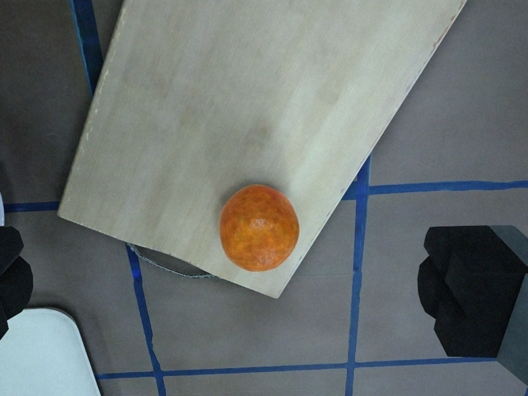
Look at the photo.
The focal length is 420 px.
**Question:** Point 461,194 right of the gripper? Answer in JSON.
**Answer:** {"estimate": true}

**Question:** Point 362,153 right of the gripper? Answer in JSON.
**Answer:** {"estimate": true}

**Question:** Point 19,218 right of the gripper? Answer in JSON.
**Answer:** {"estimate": false}

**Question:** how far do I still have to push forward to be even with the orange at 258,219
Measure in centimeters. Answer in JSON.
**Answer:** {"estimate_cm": 22}

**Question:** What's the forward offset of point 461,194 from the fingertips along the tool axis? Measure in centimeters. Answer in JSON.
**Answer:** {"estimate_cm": 31}

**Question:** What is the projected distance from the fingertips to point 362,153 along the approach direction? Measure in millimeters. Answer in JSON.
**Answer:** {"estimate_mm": 290}

